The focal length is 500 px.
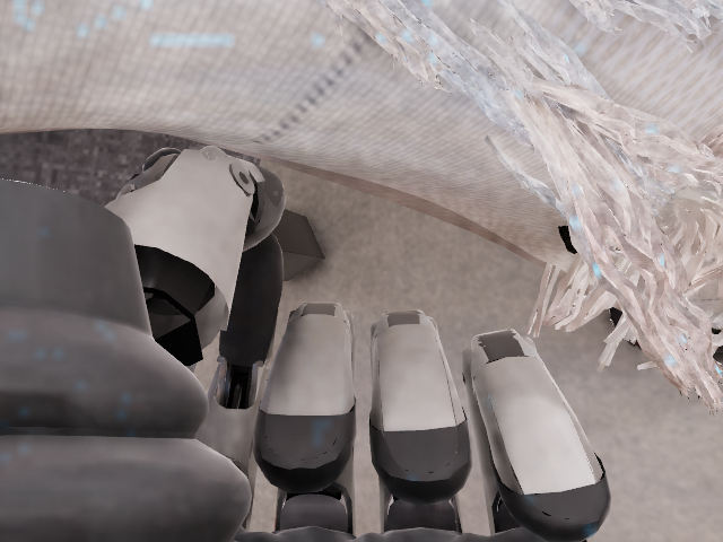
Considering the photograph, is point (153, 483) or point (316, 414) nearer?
point (153, 483)

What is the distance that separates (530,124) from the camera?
0.06 metres

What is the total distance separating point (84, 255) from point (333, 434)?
35 millimetres

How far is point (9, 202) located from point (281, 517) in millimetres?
73

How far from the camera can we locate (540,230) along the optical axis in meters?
0.12

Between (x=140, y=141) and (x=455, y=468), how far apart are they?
122 millimetres

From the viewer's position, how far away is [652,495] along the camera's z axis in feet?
1.16

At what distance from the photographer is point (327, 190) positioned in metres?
0.48

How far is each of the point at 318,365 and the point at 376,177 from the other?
1.64 inches

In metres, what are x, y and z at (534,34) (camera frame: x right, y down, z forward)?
(0.022, -0.030, 0.062)

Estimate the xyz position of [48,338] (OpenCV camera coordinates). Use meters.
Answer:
(-0.020, 0.004, 0.031)

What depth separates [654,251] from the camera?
0.07 metres

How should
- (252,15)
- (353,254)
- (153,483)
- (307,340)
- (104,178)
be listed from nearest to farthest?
(153,483) < (252,15) < (307,340) < (104,178) < (353,254)

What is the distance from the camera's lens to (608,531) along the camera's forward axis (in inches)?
14.30

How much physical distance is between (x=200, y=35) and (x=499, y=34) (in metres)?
0.04

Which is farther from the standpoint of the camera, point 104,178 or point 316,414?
point 104,178

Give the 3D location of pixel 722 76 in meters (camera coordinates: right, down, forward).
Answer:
(0.059, -0.032, 0.081)

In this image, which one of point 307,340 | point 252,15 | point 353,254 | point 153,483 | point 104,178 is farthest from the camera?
point 353,254

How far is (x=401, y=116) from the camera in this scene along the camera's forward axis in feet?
0.23

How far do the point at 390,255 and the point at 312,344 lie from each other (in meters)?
0.38

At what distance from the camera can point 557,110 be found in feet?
0.24

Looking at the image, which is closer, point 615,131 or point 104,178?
point 615,131

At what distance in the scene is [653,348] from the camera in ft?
0.24
